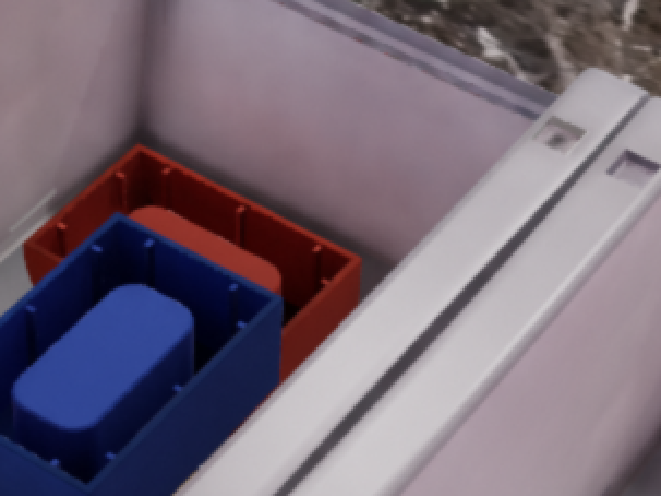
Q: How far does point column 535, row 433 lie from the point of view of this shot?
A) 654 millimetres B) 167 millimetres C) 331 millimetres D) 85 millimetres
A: C) 331 millimetres
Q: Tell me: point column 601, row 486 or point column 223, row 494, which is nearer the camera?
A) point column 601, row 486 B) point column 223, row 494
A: B) point column 223, row 494
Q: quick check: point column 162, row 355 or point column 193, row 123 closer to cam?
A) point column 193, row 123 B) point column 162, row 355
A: B) point column 162, row 355
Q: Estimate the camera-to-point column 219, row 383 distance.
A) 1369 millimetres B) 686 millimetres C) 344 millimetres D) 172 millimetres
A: C) 344 millimetres
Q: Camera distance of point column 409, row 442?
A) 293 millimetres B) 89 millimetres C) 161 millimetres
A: A) 293 millimetres
